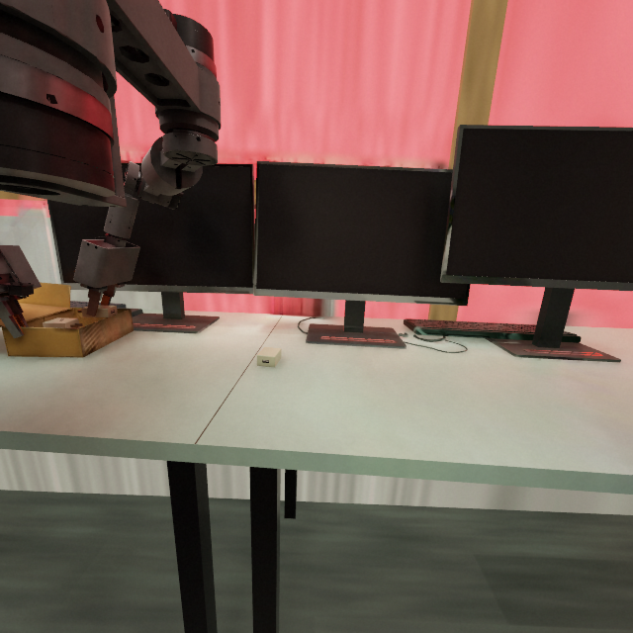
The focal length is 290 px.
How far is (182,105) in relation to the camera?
32.9cm

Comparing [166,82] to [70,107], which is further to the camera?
[166,82]

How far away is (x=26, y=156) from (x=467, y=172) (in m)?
0.626

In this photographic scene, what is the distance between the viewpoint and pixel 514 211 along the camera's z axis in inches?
22.00

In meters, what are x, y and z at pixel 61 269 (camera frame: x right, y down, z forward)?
(-0.648, -0.120, 0.735)

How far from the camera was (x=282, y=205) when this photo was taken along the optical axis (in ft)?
2.117

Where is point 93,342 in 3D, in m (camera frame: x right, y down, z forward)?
(-0.440, 0.052, 0.570)

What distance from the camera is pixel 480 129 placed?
0.533 metres

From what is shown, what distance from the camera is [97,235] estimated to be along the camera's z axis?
0.713 m

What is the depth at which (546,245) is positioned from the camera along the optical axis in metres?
0.568

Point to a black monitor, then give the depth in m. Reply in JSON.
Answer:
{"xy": [332, 246], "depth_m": 0.658}

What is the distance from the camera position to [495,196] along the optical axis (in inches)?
21.87

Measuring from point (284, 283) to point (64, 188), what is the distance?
520mm

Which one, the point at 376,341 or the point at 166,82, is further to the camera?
the point at 376,341

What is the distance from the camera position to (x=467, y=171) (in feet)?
1.803

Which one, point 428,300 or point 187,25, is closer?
point 187,25

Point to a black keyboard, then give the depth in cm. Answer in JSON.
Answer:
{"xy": [516, 334], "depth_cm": 72.5}

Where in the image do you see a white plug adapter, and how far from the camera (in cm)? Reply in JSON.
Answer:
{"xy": [271, 354], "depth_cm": 53.9}

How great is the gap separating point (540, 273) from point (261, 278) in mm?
587

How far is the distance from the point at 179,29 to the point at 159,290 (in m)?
0.546
